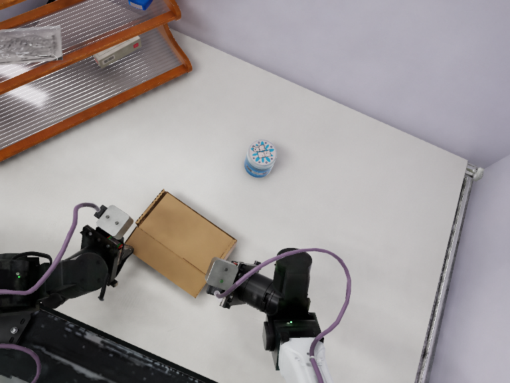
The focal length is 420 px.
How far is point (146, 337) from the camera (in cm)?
82.9
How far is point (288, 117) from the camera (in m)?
1.035
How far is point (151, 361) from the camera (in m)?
0.815
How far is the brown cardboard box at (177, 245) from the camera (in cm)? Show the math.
Physical span ≈ 14.1 cm
Opposite edges: (158, 272), (200, 214)
Span in pixels = √((200 − 158)² + (272 − 214)²) = 72 px
Depth = focal length × physical span ÷ span in pixels = 420 × 14.1 ÷ 72 = 82.2 cm
